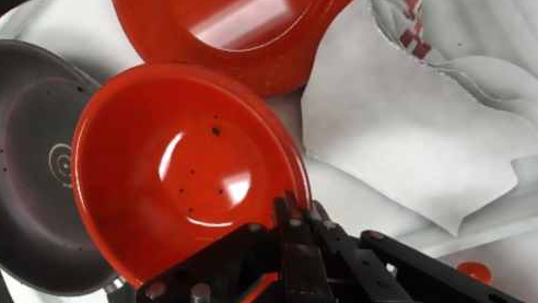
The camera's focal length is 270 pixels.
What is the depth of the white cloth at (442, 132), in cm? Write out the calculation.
Actual size ≈ 19.1 cm
Edge pixels: (322, 38), (512, 188)
Size in the image = √((512 − 322)² + (188 − 38)²) = 242 px
Depth = focal length × actual size ÷ size in the image = 270 × 19.1 ÷ 242 = 21.3 cm
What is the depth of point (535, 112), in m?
0.163
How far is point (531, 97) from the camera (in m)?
0.173
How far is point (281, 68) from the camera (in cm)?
24.2
